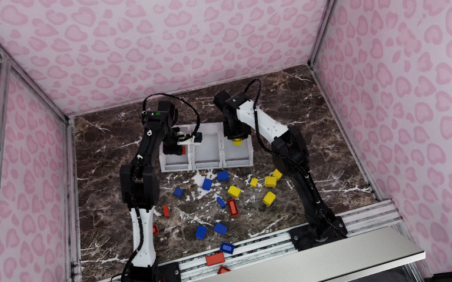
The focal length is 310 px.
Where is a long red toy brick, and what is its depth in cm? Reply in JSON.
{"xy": [233, 205], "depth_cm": 115.5}
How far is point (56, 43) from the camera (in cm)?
107.3
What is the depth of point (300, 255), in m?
0.239
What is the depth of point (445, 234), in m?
0.952
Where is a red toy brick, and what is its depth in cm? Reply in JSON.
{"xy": [211, 262], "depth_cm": 106.5}
